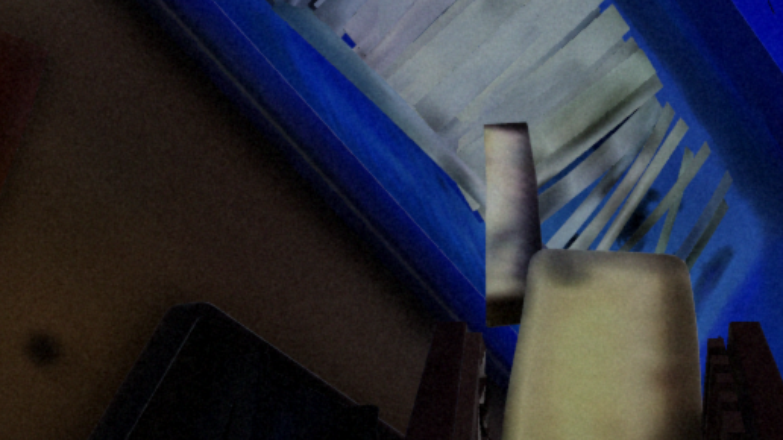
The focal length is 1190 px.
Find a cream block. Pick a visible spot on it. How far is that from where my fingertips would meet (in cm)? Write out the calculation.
Where the fingertips would meet: pixel (596, 396), depth ~ 15.8 cm
Cream block: pixel (595, 358), depth ~ 17.2 cm
Forward = object depth - fingertip depth = 17.2 - 15.8 = 1.4 cm
Right of the fingertips ~ 0.0 cm
Down from the fingertips ~ -0.4 cm
Straight-line distance = sqrt(forward**2 + right**2 + down**2) = sqrt(1.4**2 + 0.0**2 + (-0.4)**2) = 1.5 cm
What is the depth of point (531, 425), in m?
0.158
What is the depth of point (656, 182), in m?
0.417
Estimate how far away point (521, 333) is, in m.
0.180
